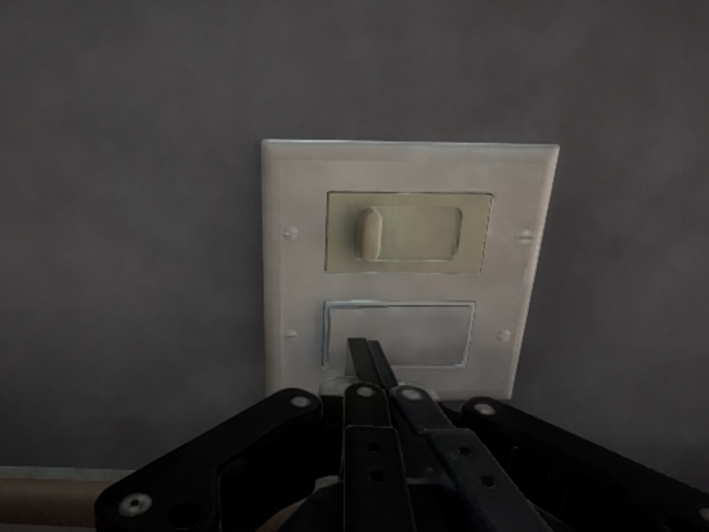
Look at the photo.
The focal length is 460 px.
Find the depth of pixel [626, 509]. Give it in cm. 9.4 cm
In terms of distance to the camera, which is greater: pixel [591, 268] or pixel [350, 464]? Pixel [591, 268]
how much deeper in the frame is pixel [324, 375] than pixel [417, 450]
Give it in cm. 10.3 cm
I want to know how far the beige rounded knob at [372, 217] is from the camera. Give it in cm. 18.3 cm
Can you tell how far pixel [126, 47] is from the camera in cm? 16.7 cm
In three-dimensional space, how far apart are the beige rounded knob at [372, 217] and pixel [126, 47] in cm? 11.1 cm
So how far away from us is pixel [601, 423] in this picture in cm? 24.1 cm
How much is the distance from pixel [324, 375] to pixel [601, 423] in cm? 14.6 cm
